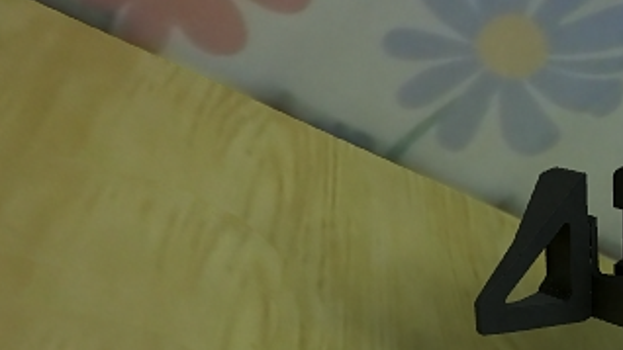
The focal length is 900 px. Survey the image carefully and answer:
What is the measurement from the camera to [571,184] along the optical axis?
1.174 ft

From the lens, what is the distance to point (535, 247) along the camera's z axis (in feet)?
1.13

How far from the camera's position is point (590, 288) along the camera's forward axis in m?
0.38

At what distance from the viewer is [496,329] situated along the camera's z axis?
33.7cm
